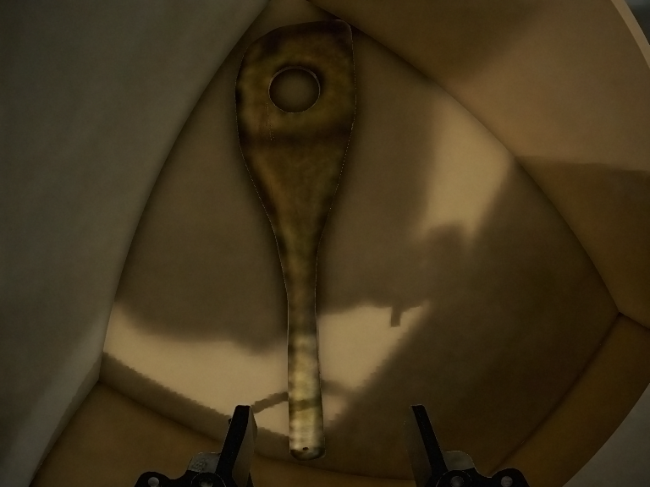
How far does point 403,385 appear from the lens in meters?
0.187

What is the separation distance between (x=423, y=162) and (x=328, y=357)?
0.423ft

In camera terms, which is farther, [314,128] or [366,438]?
[366,438]

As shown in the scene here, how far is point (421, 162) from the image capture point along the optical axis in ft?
0.487

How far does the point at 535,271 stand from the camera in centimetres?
17.9

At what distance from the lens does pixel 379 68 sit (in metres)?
0.133

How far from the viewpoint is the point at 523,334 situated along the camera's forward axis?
0.194m

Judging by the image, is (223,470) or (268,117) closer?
(223,470)

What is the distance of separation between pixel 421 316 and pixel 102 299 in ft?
0.635

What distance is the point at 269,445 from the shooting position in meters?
0.190

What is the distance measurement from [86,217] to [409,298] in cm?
17.0

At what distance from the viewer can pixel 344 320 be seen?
6.57 inches

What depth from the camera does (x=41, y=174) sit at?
0.160 ft

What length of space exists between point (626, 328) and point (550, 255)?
21.4cm

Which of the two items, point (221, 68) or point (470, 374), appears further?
point (470, 374)

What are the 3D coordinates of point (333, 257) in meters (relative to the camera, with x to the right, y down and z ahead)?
(0.005, 0.008, 0.156)

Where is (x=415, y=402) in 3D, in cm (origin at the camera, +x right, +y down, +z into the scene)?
(7.1, 12.4, 19.5)
